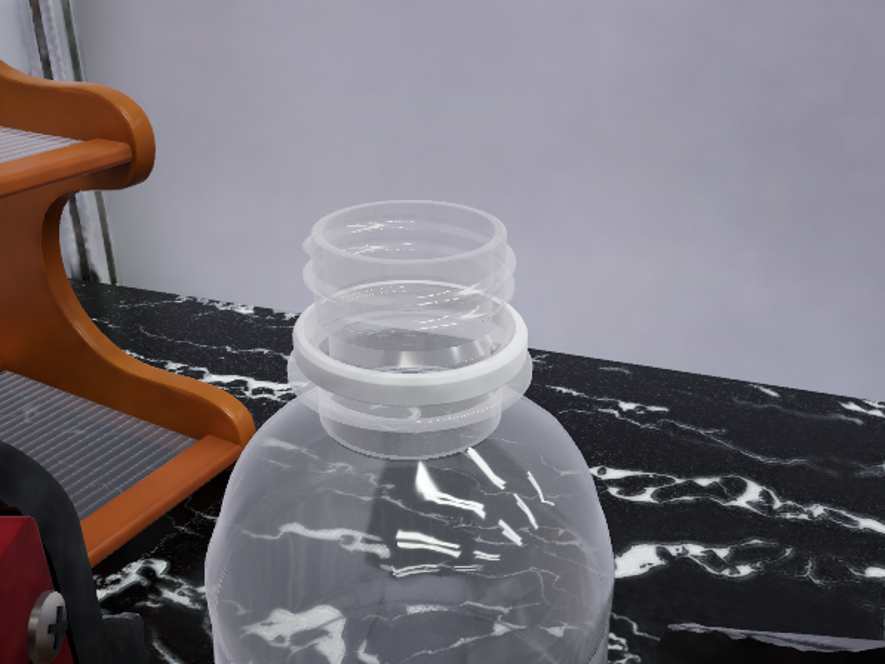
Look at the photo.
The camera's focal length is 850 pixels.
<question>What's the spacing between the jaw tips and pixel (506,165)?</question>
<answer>about 444 millimeters</answer>
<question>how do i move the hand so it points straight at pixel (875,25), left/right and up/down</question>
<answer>right 242 millimeters and up 51 millimeters</answer>
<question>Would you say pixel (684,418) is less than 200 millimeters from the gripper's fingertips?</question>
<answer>no</answer>
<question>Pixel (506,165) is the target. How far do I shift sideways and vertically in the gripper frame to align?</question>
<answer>right 56 millimeters and down 41 millimeters</answer>
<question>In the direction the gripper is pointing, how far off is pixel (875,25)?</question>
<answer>about 373 millimeters</answer>
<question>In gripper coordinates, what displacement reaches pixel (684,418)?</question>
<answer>right 144 millimeters, down 140 millimeters and forward 287 millimeters</answer>
